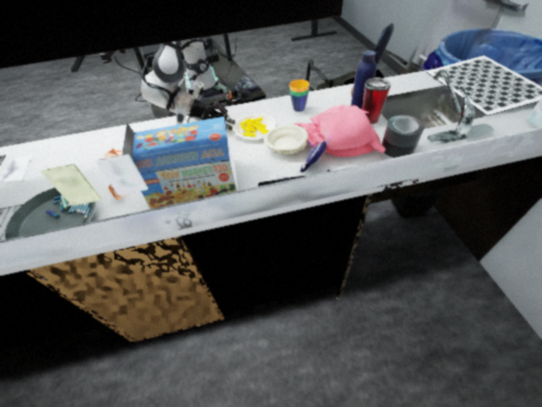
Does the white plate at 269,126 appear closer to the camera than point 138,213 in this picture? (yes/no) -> no
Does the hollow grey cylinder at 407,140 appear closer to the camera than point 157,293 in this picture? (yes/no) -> yes
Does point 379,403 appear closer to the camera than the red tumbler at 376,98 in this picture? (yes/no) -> no
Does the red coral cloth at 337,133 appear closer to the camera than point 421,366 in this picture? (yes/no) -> yes
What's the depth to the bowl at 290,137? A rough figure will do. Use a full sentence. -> In camera coordinates, the bowl at 290,137 has a depth of 110 centimeters.
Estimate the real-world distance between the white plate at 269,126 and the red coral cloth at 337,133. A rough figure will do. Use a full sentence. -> The red coral cloth at 337,133 lies at a distance from the white plate at 269,126 of about 32 centimeters.
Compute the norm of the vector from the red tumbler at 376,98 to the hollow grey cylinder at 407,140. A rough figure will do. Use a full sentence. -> The hollow grey cylinder at 407,140 lies at a distance from the red tumbler at 376,98 of about 22 centimeters.
